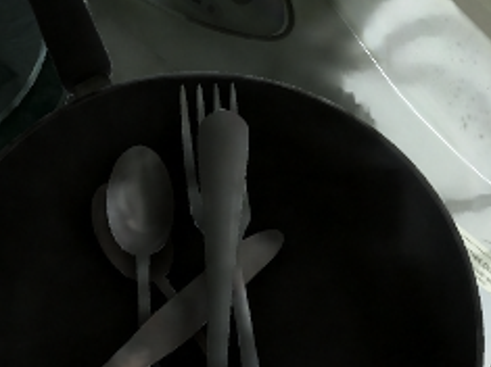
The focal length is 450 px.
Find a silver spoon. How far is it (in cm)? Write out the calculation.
Location: (126, 209)
Edge pixels: (115, 237), (169, 237)
Apparent size = 169 - 115 = 54 px
Actual size ≈ 2.3 cm
Distance = focal length · actual size / apparent size = 450 · 2.3 / 54 = 19.2 cm
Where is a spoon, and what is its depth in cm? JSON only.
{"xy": [124, 259], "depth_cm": 18.5}
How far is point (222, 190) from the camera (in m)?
0.15
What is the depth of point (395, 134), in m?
0.27
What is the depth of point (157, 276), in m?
0.18
